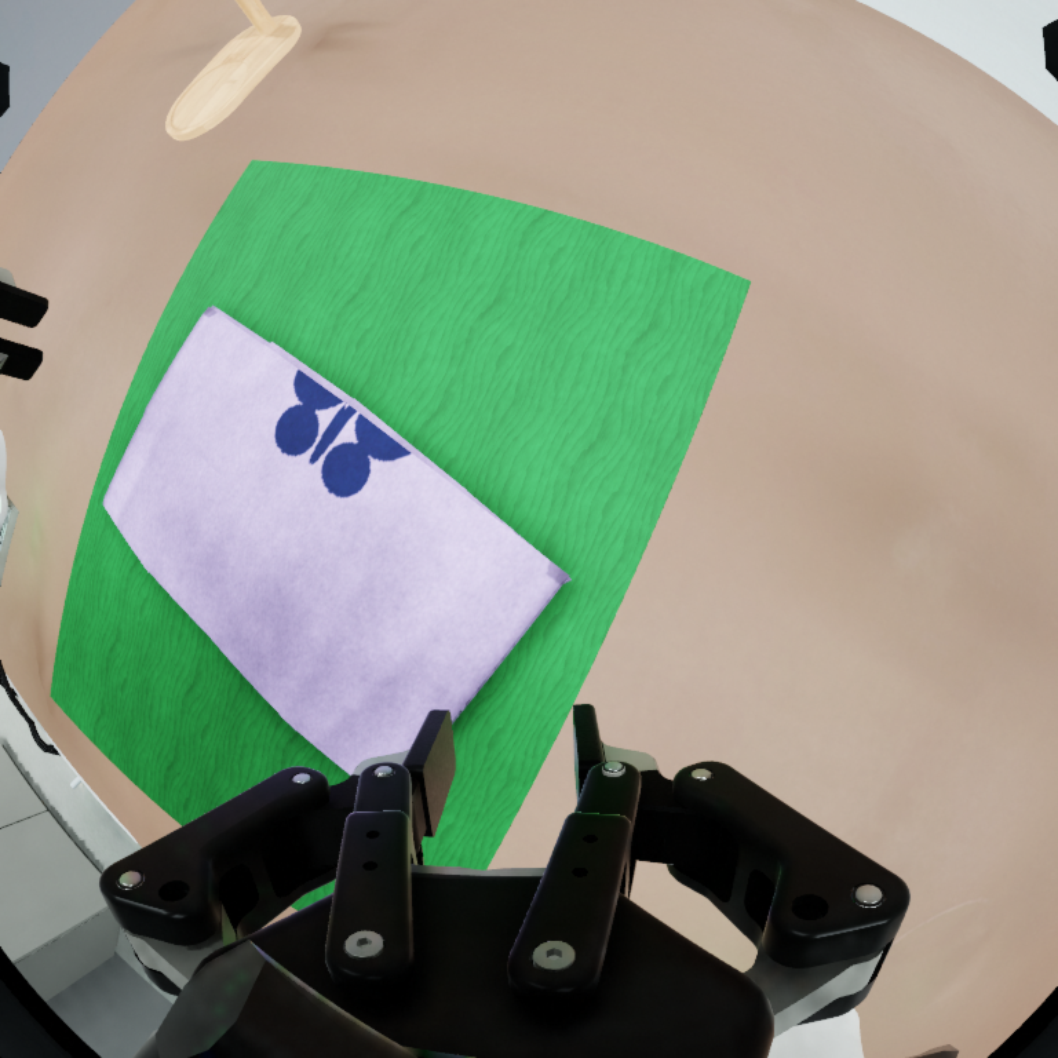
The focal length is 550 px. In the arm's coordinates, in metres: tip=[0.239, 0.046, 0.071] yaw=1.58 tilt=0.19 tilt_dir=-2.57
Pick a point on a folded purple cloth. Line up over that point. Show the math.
Folded purple cloth: pixel (295, 593)
Going straight down, the gripper lands at: (549, 671)
Gap right in the picture ≈ -0.128 m
Gap up in the picture ≈ 0.041 m
Picture right, in the arm's axes = (cos(yaw), sin(yaw)) = (cos(1.58), sin(1.58)) = (-0.009, 1.000)
Picture up, in the arm's axes = (-sin(yaw), cos(yaw)) = (-1.000, -0.009)
Move = gap right × picture right + gap up × picture up = -0.128 × (-0.009, 1.000) + 0.041 × (-1.000, -0.009) = (-0.040, -0.128) m
Target = tip + move = (0.239, 0.046) + (-0.040, -0.128) = (0.199, -0.082) m
Distance to move = √((-0.040)² + (-0.128)²) = 0.134 m
Lined up before moving (within 0.02 m)? 0.134 ≥ 0.02, so no
